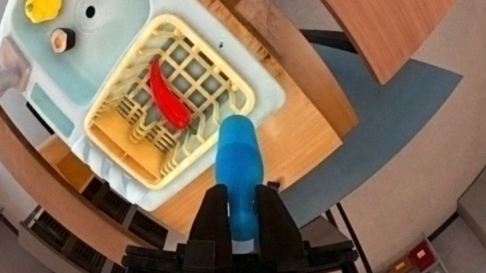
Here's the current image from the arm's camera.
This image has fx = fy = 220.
> closer to the fingers: the yellow dish rack at x=135, y=153 or the yellow bell pepper at x=38, y=2
yellow dish rack
> closer to the fingers: the red chili pepper at x=158, y=88 or the gray faucet at x=7, y=50
red chili pepper
